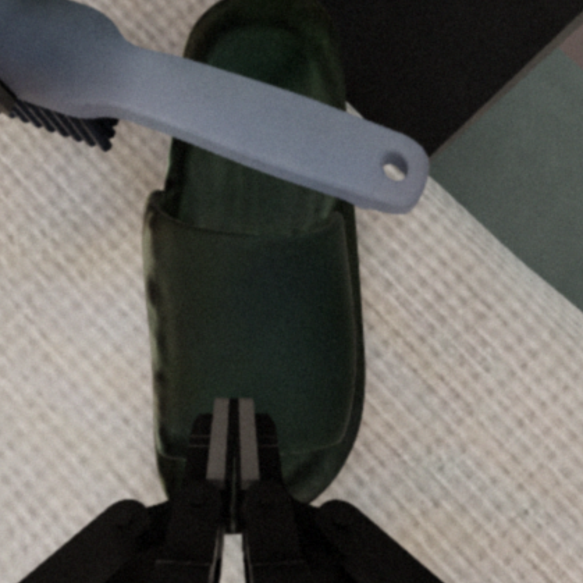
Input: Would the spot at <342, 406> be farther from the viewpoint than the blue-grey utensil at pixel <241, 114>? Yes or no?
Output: Yes.
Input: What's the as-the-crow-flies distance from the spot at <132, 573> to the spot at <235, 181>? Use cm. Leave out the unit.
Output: 18.2
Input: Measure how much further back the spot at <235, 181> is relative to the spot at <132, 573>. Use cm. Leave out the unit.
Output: 12.9
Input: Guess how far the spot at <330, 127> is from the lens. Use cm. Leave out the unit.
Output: 15.0
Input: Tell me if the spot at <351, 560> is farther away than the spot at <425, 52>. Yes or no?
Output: No.
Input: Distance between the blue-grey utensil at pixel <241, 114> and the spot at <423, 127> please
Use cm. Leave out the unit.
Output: 40.4
